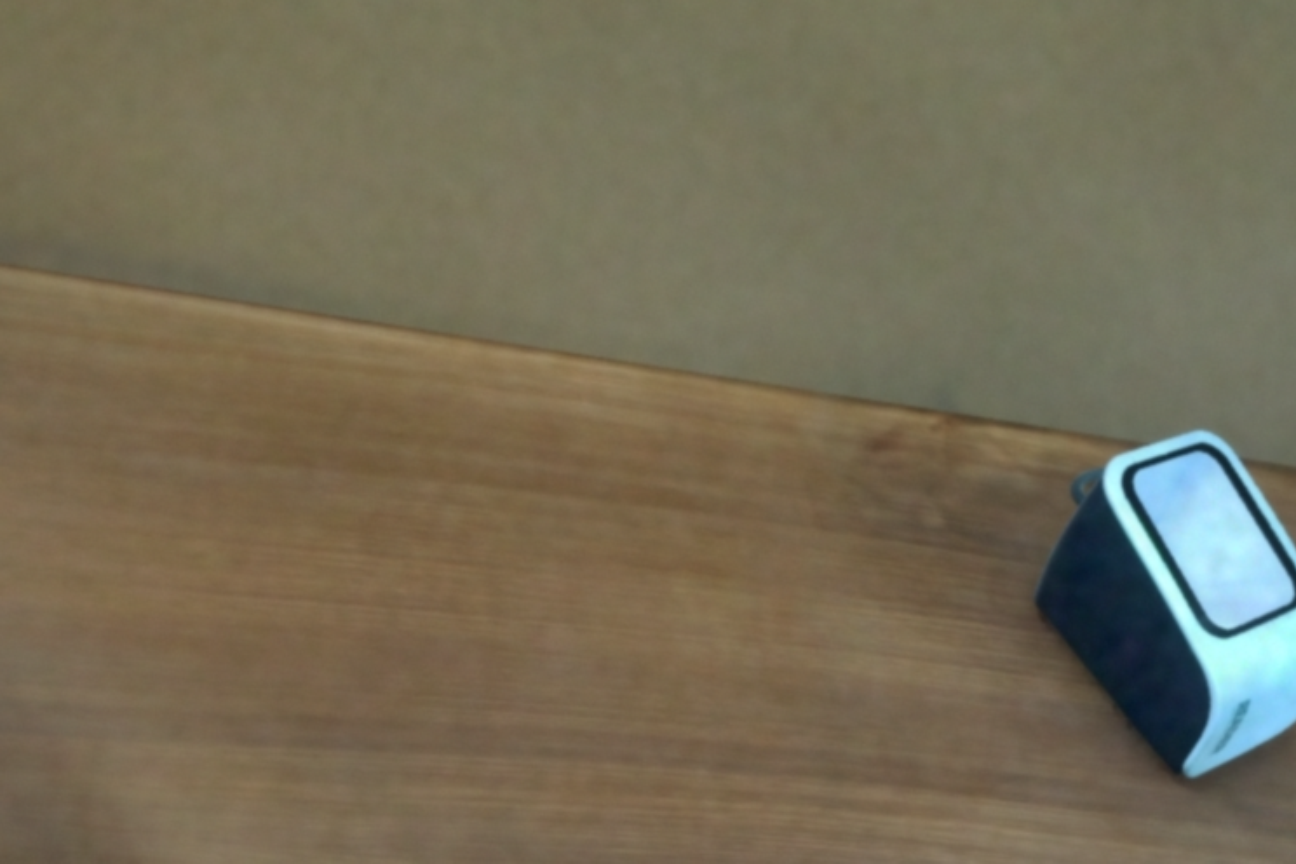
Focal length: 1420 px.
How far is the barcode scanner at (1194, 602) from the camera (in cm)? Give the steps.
Actual size ≈ 14.0 cm
Endpoints: (1096, 481), (1292, 723)
Size in pixels = √((1292 − 1096)² + (723 − 481)²) = 311 px
Depth = focal length × actual size / size in pixels = 1420 × 14.0 / 311 = 63.9 cm
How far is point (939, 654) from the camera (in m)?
0.62
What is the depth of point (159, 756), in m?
0.50
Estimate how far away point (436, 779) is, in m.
0.52
